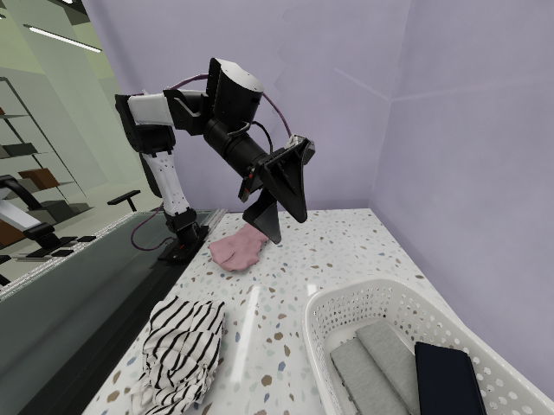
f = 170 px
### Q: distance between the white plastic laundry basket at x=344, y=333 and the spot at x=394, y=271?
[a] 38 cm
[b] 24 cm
b

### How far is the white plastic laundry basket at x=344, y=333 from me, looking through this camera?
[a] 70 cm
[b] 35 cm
b

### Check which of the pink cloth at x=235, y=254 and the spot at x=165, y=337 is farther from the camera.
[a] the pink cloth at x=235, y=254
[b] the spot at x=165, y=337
a

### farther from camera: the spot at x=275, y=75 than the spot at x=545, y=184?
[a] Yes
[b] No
a

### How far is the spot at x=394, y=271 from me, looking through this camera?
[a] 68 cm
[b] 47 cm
b

